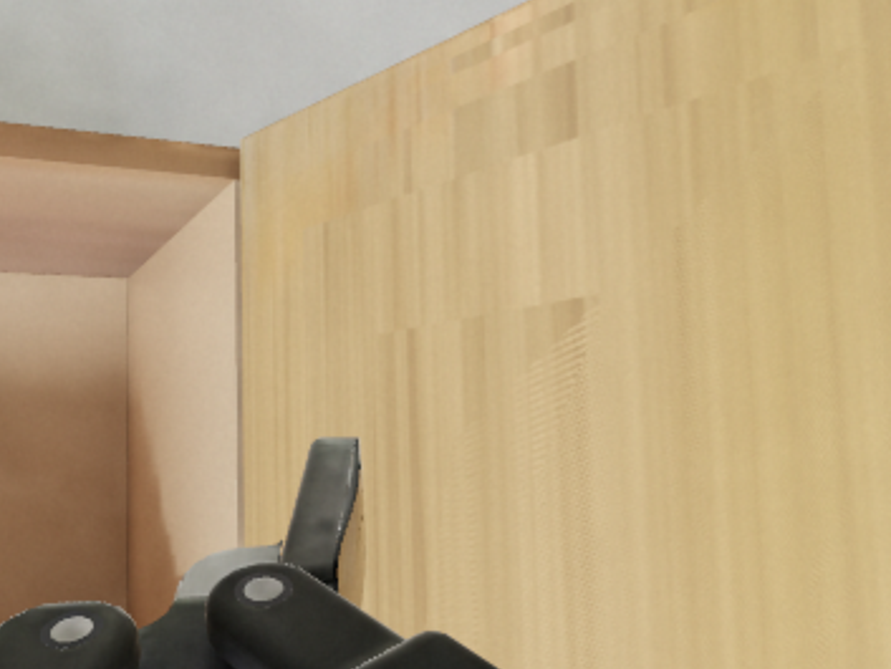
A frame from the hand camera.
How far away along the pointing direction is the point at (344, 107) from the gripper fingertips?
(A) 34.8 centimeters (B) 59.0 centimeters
(A) 34.8 centimeters
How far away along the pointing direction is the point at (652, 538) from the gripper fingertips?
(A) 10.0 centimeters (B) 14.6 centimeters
(B) 14.6 centimeters
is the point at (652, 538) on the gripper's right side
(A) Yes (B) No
(A) Yes
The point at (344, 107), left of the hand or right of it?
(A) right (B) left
(B) left
